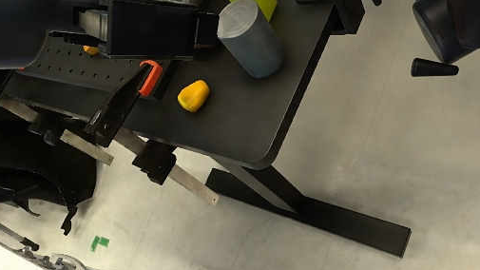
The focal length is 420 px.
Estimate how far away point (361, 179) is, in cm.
109.5
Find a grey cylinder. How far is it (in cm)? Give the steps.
Position in the image: (240, 30)
Edges: (227, 4), (271, 74)
Apparent span = √((271 - 227)² + (74 - 4)²) = 83 px
Real span ≈ 7.3 cm
Depth = focal length · real span / apparent span = 420 · 7.3 / 83 = 36.9 cm
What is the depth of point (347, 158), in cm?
113.5
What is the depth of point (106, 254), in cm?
138.3
